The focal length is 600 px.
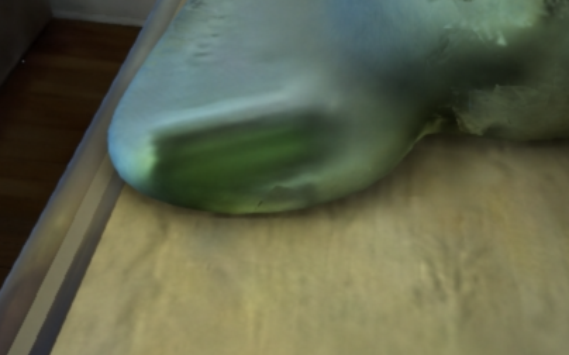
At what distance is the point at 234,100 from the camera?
0.488ft

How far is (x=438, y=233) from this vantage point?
0.133 metres

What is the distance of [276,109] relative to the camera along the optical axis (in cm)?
14.6

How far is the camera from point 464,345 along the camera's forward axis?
11.4 centimetres

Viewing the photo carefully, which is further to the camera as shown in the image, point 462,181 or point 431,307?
point 462,181

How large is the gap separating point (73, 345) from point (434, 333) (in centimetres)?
6.9

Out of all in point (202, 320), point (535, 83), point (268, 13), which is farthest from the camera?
point (268, 13)

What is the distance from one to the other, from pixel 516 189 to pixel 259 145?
0.206ft

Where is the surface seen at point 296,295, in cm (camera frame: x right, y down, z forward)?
(0.3, 2.4, 12.1)

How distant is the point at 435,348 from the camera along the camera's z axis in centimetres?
11.3

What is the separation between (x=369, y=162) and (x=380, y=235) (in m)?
0.017

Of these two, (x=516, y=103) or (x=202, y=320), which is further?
(x=516, y=103)

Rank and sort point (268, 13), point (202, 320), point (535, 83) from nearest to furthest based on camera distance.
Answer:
point (202, 320)
point (535, 83)
point (268, 13)

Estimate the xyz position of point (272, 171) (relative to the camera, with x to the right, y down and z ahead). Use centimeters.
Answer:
(-0.3, -0.1, 13.1)

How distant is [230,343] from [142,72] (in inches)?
3.08

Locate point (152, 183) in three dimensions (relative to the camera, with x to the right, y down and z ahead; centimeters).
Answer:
(-2.9, 0.1, 13.2)

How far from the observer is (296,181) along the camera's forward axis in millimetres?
130

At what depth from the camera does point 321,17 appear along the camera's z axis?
173 mm

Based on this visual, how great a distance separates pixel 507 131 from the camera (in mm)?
149

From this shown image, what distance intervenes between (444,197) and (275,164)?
4.1 centimetres

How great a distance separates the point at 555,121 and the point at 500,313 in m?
0.056

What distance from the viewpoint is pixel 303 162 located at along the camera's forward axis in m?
0.133
